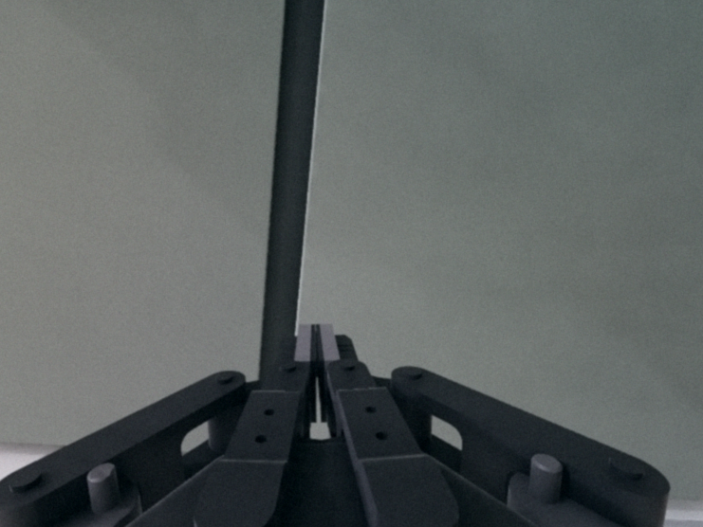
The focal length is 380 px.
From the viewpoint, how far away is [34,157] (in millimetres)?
257

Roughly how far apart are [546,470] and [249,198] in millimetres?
259

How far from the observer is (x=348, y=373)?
0.360ft

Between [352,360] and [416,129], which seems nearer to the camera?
[352,360]

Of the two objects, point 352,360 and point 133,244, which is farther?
point 133,244

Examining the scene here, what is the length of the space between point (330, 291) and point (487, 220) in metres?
0.127

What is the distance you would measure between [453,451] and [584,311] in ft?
0.860

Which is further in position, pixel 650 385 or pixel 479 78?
pixel 650 385

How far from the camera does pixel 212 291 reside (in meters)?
0.298

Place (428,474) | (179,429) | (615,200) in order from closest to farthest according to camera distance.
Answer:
(428,474) < (179,429) < (615,200)

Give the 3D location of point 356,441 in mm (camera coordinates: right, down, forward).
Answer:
(0, 34, 73)

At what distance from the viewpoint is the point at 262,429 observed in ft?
0.246

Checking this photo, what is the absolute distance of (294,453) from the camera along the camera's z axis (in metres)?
0.077

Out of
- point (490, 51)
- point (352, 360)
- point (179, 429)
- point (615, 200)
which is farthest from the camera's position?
point (615, 200)

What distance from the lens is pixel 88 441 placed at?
0.076m

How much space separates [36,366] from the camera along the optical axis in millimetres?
286

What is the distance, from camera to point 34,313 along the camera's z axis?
0.277m

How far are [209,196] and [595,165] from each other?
11.32 inches

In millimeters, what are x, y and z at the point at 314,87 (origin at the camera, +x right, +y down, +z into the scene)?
(-31, -133, 285)

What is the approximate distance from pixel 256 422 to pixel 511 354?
28.5 centimetres

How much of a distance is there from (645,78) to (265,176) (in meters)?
0.278

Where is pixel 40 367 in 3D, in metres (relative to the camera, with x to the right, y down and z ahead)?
(-0.263, 0.088, 0.286)

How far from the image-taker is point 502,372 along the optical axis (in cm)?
32.2
